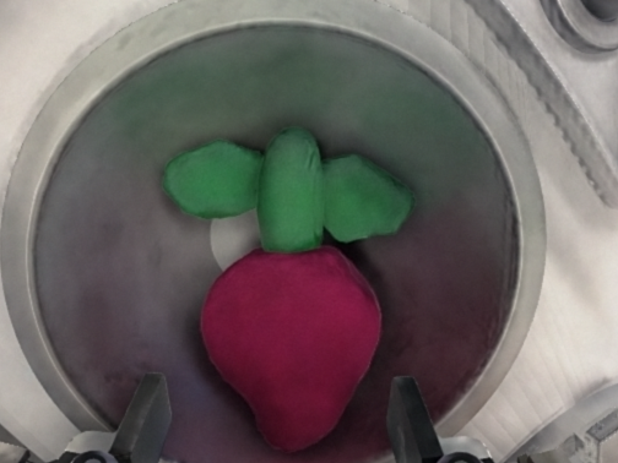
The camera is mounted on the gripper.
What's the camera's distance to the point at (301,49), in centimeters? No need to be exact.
13 cm
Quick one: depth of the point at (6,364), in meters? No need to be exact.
0.12 m
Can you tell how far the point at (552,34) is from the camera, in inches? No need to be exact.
4 in
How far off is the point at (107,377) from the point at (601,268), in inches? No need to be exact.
7 in
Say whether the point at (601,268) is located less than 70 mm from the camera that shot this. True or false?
false
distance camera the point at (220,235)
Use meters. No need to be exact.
0.18 m
